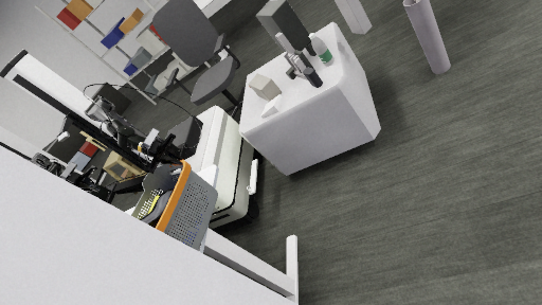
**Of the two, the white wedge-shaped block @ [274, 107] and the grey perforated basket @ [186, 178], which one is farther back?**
The white wedge-shaped block, I'd say.

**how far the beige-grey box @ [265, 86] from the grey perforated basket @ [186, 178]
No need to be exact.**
roughly 3 ft

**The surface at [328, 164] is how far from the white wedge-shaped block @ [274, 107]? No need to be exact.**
Around 2 ft.

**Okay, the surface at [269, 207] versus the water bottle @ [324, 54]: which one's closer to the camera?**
The water bottle @ [324, 54] is closer.

